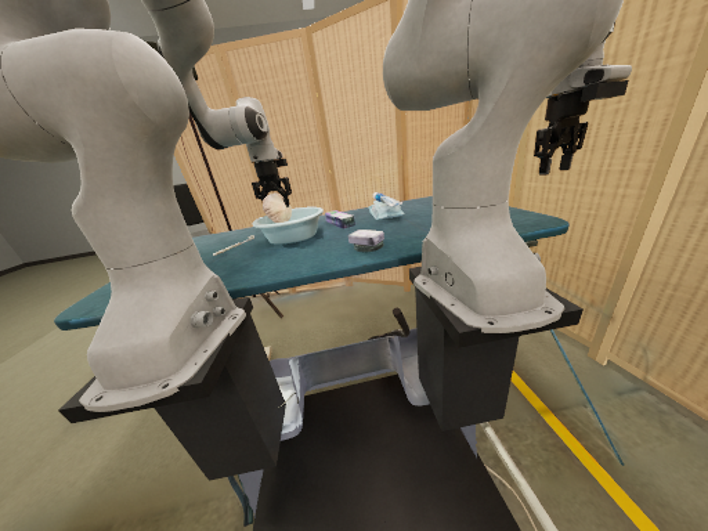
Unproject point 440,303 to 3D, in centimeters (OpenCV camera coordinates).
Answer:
(13.4, 5.9, 36.6)

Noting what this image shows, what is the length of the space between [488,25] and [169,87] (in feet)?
1.167

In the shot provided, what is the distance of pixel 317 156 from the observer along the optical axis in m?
1.618

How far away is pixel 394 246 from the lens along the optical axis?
2.213 feet

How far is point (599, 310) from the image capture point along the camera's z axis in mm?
1020

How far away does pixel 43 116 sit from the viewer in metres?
0.242

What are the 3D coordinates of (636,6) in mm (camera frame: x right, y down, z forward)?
(869, -797, 724)

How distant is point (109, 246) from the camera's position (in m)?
0.298

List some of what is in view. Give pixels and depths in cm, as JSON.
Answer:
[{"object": "light blue basin", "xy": [297, 224], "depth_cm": 80.3}, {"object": "pale purple small box", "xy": [376, 235], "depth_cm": 65.4}, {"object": "purple white toothpaste box", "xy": [342, 217], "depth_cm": 92.2}, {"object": "light blue wet wipes pack", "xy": [383, 209], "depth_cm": 96.9}]

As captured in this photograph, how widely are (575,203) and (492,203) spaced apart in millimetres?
1022

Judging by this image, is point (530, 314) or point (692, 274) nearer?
point (530, 314)

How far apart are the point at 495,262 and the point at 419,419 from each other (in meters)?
0.684

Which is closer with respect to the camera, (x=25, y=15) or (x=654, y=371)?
(x=25, y=15)

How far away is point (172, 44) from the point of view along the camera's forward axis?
0.495m

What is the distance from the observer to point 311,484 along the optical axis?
65.5cm

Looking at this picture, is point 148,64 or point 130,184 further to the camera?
point 130,184

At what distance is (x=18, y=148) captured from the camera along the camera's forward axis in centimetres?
26.9

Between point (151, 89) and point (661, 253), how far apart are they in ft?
4.539
